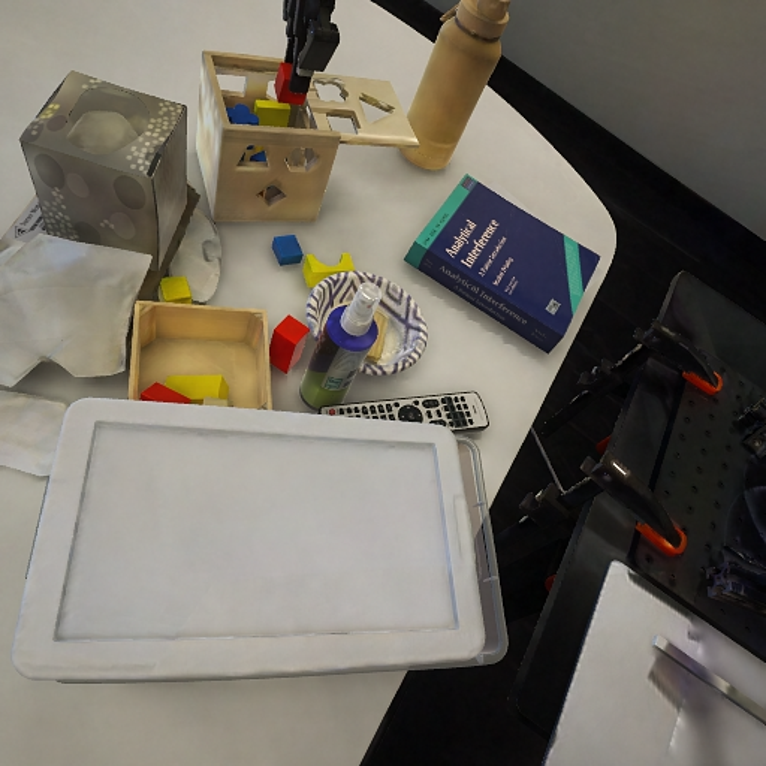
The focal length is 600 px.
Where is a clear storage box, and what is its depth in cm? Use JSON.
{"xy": [489, 617], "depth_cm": 50.6}
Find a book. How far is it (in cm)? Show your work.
Location: (479, 270)
Opposite edges: (435, 215), (577, 307)
Size in pixels = √((577 - 435)² + (307 - 215)²) = 169 px
True size ≈ 23.5 cm
Distance = focal length × true size / size in pixels = 600 × 23.5 / 169 = 83.4 cm
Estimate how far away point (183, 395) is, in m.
0.605
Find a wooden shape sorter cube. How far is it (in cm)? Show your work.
Location: (243, 196)
Opposite edges: (196, 134), (412, 148)
Size in pixels = √((412 - 196)² + (148 - 134)²) = 216 px
True size ≈ 27.6 cm
Distance = focal length × true size / size in pixels = 600 × 27.6 / 216 = 76.7 cm
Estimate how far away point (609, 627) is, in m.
0.482
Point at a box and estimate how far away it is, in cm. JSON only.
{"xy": [102, 154], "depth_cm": 53.1}
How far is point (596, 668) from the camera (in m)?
0.462
